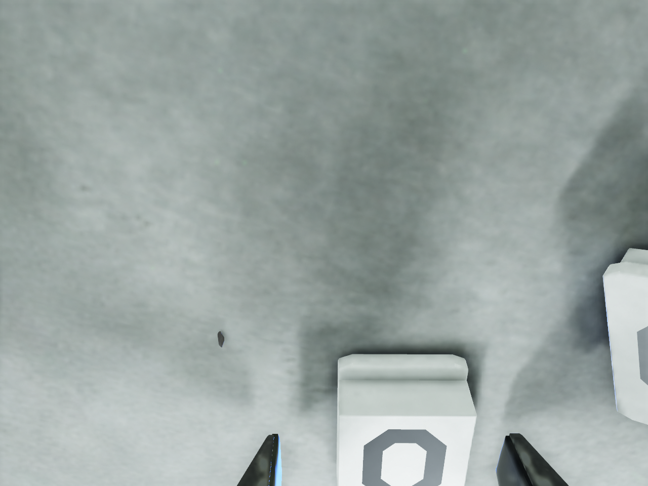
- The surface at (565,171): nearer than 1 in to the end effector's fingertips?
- No.
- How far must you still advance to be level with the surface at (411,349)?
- Something like 0.3 in.
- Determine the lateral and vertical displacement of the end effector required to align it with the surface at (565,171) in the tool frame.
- You'd move 0.9 in to the right and 2.0 in up.
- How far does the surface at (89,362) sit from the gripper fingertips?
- 2.2 in in a straight line.
